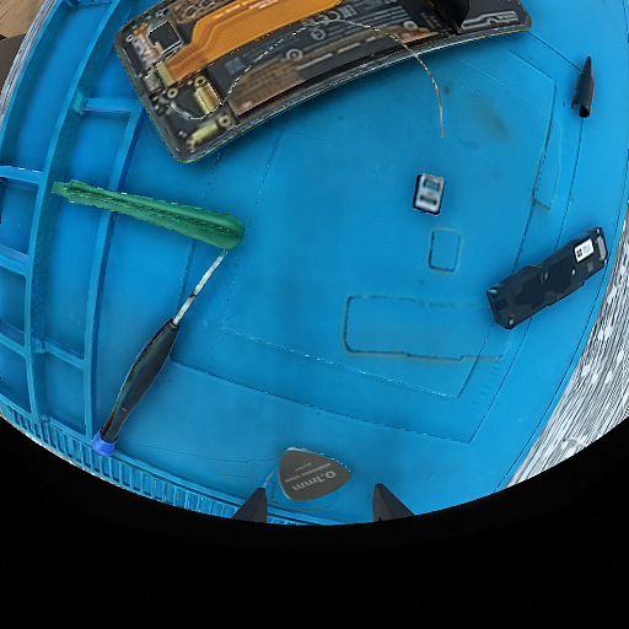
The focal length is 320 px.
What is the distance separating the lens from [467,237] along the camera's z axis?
11.0cm

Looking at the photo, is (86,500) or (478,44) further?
(478,44)

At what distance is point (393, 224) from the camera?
0.358ft

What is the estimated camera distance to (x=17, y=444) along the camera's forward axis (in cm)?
1.1

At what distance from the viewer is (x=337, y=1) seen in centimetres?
7.8

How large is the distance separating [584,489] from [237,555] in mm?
28

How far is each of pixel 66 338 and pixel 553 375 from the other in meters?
0.230

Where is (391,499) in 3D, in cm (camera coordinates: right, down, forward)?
(2.8, 6.7, 10.1)

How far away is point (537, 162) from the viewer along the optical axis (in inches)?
3.97

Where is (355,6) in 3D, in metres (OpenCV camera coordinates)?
(0.015, -0.111, 0.079)

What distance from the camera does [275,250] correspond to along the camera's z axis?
0.112 m

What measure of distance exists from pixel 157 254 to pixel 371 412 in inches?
4.12

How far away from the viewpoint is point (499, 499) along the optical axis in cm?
1.4

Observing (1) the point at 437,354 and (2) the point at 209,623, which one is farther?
(1) the point at 437,354

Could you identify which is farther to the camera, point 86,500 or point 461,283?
point 461,283

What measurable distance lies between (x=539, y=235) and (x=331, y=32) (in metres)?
0.112

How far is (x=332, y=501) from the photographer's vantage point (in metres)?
0.140
